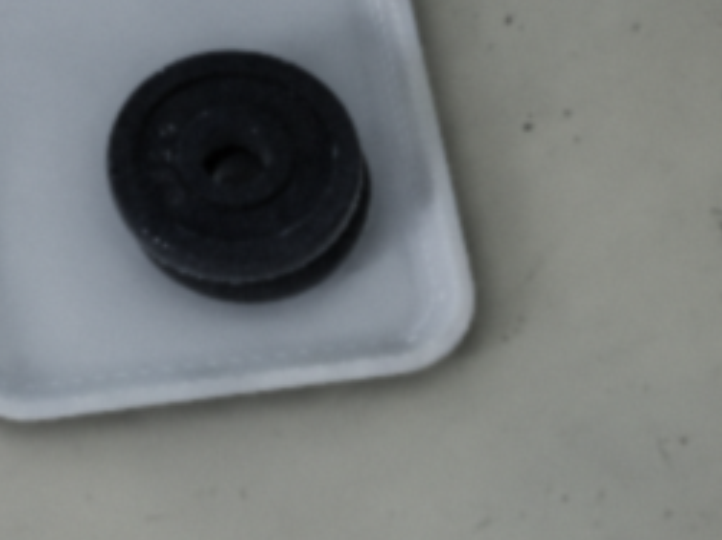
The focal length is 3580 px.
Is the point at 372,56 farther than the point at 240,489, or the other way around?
the point at 372,56

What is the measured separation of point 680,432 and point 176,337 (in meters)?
0.188

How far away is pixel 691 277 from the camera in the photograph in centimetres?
135.0

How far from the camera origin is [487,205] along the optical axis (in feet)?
4.461

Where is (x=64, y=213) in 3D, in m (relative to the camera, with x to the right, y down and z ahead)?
(-0.111, -0.021, 1.340)

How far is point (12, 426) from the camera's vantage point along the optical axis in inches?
51.17

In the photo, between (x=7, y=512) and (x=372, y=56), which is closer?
(x=7, y=512)

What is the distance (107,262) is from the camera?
1.331 metres

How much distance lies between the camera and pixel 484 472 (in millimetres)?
1304

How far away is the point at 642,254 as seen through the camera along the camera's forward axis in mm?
1354

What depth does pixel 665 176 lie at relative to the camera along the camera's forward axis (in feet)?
4.499

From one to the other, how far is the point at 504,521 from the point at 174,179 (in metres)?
0.175

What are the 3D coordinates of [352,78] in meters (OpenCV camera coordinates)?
(-0.003, -0.074, 1.378)

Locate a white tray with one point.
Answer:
(30, 317)

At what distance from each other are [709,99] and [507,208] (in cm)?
9.5

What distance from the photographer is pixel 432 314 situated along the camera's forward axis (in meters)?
1.327

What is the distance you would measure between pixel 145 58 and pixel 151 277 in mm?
96

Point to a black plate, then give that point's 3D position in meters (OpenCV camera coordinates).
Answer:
[260,113], at (-0.037, -0.058, 1.333)
